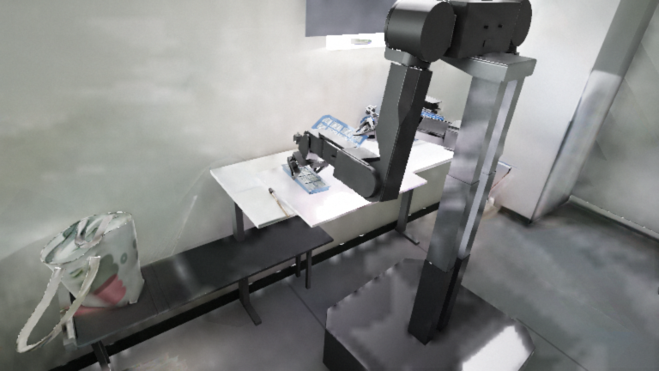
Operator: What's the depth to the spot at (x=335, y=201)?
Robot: 3.9 ft
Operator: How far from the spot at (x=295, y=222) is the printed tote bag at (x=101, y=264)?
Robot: 2.5 ft
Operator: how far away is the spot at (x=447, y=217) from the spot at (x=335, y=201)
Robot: 1.2 ft
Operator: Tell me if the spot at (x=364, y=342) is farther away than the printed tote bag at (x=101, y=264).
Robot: yes
